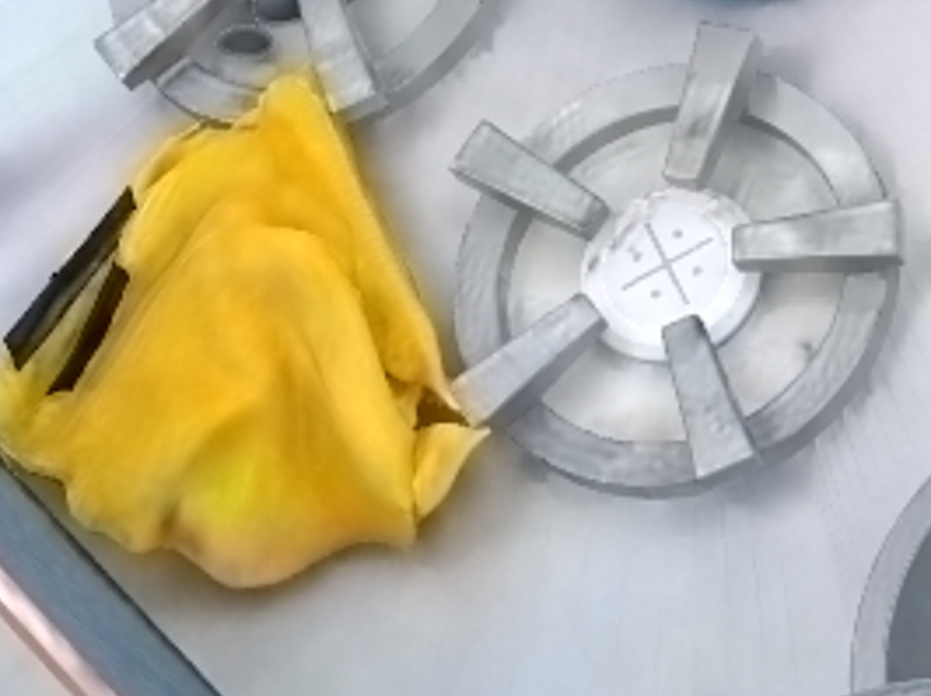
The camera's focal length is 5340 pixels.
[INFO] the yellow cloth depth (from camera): 5 feet.
